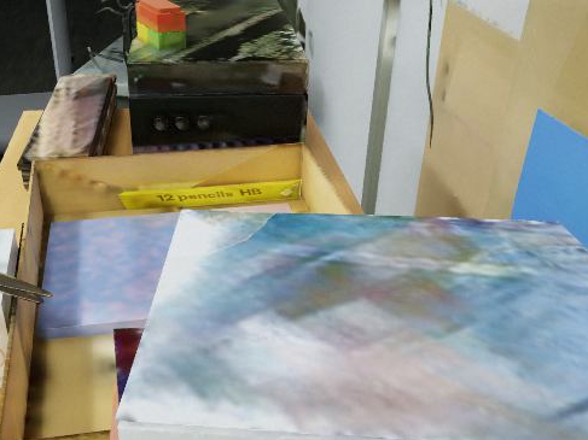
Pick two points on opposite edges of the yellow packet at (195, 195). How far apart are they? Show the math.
Physical span ≈ 23.4 cm
Endpoints: (122, 201), (299, 188)
Span in pixels = √((299 − 122)² + (201 − 188)²) = 177 px
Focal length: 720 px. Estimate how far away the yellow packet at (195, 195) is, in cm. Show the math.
Distance = focal length × physical span / span in pixels = 720 × 23.4 / 177 = 95.2 cm
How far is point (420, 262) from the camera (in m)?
0.358
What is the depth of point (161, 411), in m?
0.262
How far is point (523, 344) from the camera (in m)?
0.300
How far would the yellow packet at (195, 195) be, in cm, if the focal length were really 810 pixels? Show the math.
Distance = focal length × physical span / span in pixels = 810 × 23.4 / 177 = 107.1 cm
